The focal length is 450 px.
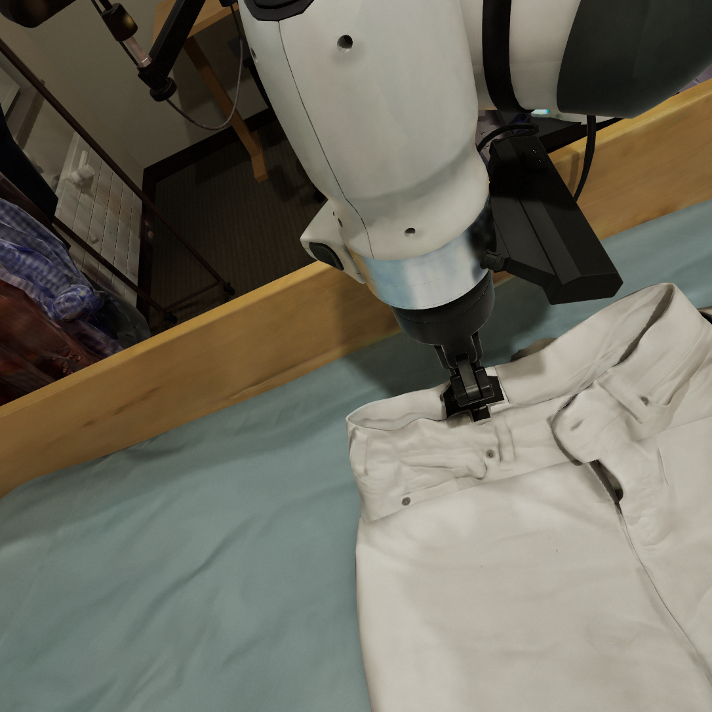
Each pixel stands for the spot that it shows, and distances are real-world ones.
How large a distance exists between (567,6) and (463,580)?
16.76 inches

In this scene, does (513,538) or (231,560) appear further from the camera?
(231,560)

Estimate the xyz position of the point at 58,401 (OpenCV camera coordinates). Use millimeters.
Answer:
(-362, 56, 549)

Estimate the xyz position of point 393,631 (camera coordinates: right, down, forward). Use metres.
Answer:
(0.034, 0.248, 0.400)

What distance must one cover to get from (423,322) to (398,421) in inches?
7.33

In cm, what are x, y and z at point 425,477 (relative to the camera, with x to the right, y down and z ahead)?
(7.2, 12.4, 45.4)

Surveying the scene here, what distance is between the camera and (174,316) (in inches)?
83.67

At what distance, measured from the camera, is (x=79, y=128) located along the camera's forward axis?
143.2 centimetres

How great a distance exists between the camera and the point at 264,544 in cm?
52.6

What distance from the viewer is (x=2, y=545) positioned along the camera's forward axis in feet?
2.09

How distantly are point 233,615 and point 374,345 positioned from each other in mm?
355

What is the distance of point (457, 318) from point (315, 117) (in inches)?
6.22

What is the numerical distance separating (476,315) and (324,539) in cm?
33.5

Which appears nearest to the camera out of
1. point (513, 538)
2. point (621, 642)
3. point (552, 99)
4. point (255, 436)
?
point (552, 99)

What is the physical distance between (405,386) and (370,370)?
0.05m

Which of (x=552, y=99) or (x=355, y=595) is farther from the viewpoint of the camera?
(x=355, y=595)

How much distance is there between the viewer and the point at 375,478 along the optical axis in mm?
439

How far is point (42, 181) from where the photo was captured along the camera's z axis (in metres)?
1.42

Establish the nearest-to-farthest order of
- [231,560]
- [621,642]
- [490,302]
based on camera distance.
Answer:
[490,302] → [621,642] → [231,560]

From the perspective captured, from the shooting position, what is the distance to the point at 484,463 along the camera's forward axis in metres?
0.43

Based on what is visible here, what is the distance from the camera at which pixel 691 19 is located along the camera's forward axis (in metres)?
0.17

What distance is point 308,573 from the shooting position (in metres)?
0.49

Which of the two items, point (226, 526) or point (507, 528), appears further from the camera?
point (226, 526)
